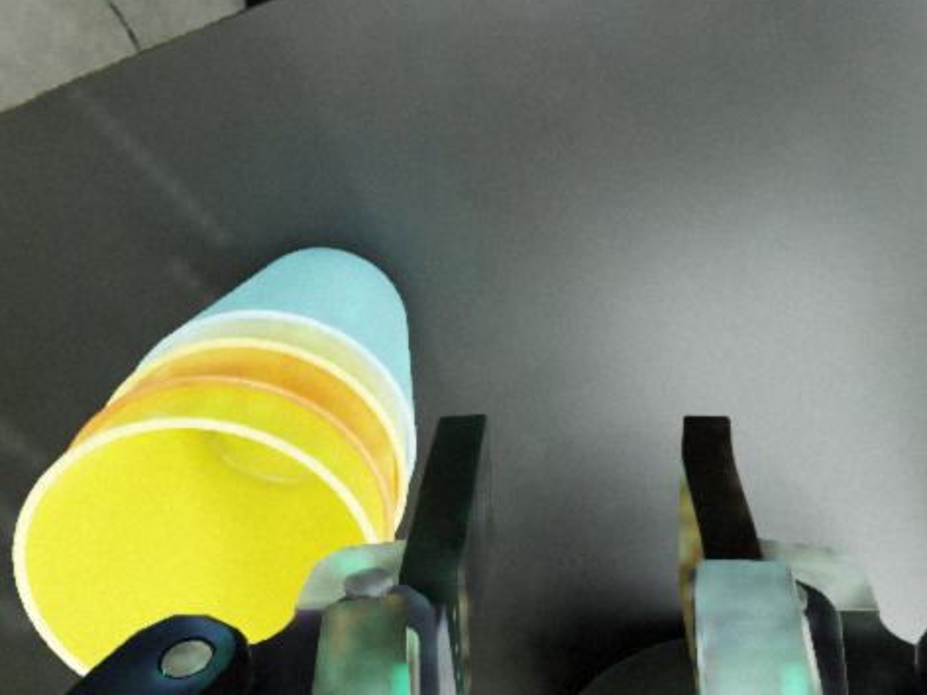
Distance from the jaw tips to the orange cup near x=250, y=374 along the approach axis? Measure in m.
Around 0.072 metres

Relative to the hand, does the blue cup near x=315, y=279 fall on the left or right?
Left

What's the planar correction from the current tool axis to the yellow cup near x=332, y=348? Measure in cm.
6.6 centimetres to the left; 3.1 centimetres down

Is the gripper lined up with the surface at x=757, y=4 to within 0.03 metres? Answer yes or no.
No

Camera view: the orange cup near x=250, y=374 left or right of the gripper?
Left

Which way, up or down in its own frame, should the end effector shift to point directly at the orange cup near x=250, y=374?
Down

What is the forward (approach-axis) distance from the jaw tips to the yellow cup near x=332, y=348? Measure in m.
Around 0.100 metres

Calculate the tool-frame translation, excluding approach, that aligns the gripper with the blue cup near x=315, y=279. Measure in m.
0.081 metres to the left; 0.031 metres down

